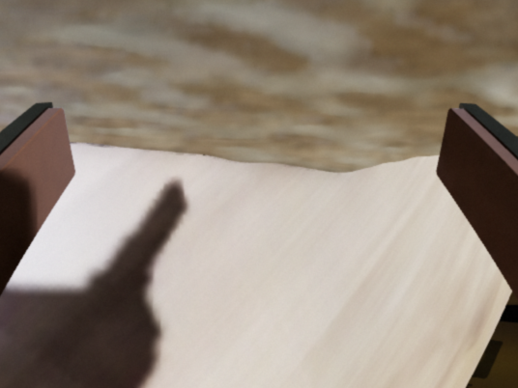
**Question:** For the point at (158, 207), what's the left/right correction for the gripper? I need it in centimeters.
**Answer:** 4 centimeters left

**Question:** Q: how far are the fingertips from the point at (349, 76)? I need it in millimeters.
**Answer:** 37 millimeters

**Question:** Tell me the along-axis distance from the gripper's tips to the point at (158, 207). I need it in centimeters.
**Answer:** 9 centimeters

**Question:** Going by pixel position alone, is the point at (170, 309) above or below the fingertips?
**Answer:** below

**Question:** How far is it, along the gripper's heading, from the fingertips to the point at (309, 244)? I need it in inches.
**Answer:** 5 inches

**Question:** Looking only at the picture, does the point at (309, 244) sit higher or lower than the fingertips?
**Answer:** lower

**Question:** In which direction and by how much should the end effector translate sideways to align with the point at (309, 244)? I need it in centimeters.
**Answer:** 3 centimeters right

